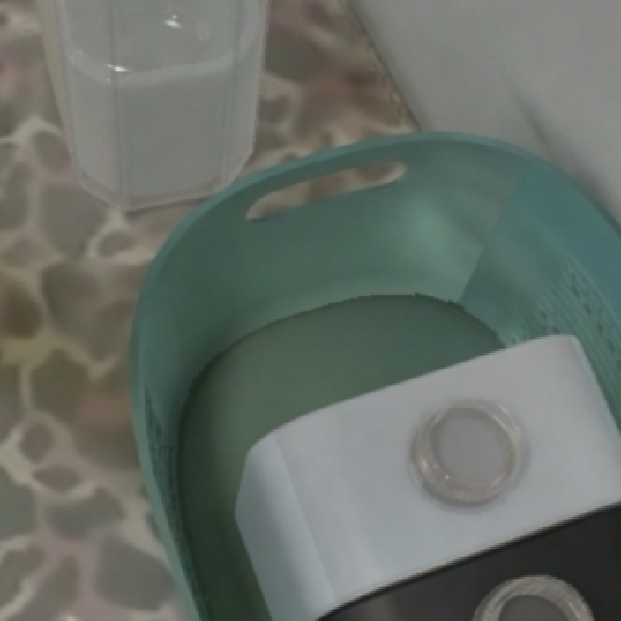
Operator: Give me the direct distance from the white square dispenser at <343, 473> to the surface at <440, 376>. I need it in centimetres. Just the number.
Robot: 4
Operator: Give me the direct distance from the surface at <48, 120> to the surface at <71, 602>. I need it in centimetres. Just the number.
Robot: 17
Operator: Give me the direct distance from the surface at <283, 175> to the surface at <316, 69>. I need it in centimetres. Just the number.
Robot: 13
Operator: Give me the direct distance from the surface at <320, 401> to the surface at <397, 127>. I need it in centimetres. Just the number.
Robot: 11
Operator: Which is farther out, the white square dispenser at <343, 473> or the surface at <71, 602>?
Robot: surface at <71, 602>
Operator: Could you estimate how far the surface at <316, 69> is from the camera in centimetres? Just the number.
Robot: 58
